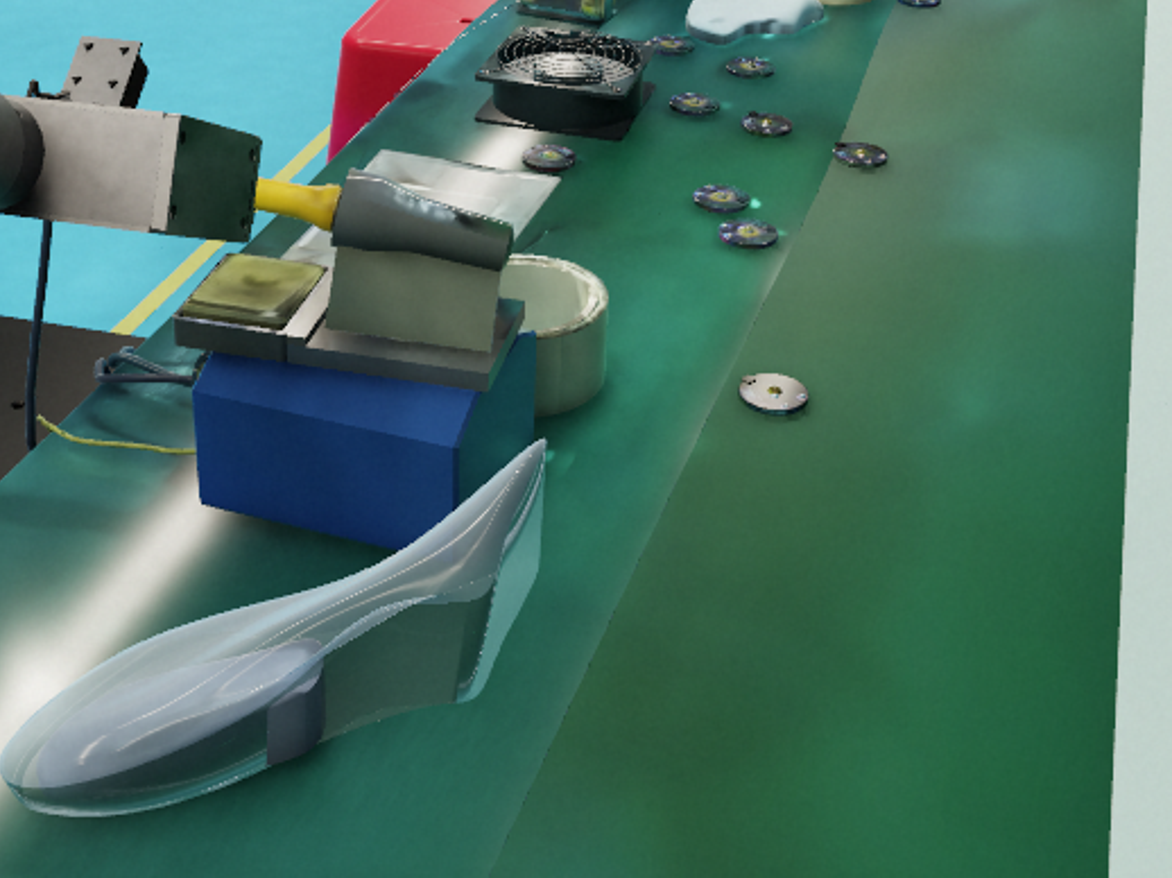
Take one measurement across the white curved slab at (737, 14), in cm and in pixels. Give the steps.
Physical span ~ 12.7 cm
Edges: (688, 14), (823, 14)
Span in pixels = 823 - 688 = 135 px
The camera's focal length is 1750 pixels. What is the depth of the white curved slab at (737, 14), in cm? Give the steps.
Depth = focal length * physical span / span in pixels = 1750 * 12.7 / 135 = 164.6 cm
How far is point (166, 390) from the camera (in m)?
1.007
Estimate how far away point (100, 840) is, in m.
0.702
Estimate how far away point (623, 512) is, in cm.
90.8
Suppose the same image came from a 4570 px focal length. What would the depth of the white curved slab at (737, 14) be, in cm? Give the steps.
Depth = focal length * physical span / span in pixels = 4570 * 12.7 / 135 = 429.9 cm
